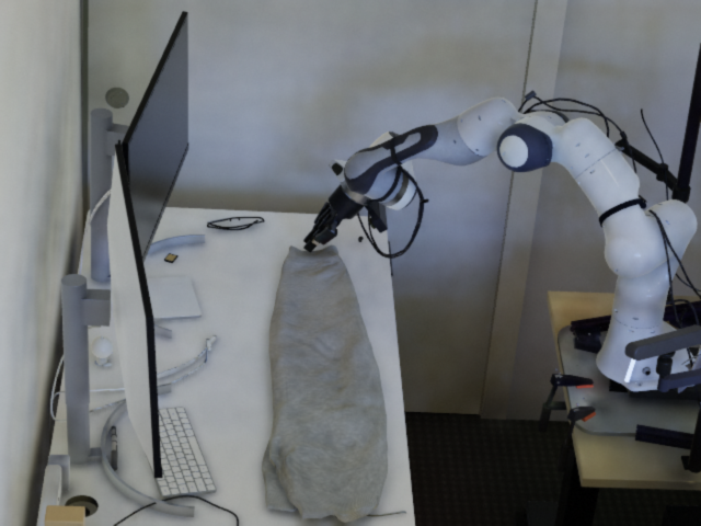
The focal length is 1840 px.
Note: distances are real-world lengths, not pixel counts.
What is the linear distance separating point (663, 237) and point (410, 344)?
1338mm

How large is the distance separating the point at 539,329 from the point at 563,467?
41.46 inches

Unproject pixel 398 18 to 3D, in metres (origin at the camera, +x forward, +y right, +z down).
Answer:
(4.465, 0.116, -0.594)

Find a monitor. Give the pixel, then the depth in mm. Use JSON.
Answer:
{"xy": [145, 401], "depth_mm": 3307}

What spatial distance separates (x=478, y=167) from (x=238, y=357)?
100.4cm

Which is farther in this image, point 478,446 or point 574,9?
point 478,446

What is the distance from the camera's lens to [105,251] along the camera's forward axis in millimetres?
4179

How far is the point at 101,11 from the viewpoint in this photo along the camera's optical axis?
14.522 ft

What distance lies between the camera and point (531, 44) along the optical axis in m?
4.513

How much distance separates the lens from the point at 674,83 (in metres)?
4.590

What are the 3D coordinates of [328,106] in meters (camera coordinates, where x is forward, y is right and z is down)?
(4.595, -0.056, -0.390)

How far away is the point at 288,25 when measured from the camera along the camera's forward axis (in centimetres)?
446.6

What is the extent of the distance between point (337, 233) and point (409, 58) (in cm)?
46.9

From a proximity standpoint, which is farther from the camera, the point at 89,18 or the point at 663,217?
the point at 89,18

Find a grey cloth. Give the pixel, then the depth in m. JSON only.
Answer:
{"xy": [332, 414], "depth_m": 3.799}

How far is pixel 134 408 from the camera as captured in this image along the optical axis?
339.4 centimetres

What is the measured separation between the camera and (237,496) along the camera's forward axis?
3632mm

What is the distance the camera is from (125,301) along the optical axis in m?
3.332

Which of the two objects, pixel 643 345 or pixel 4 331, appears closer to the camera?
pixel 4 331
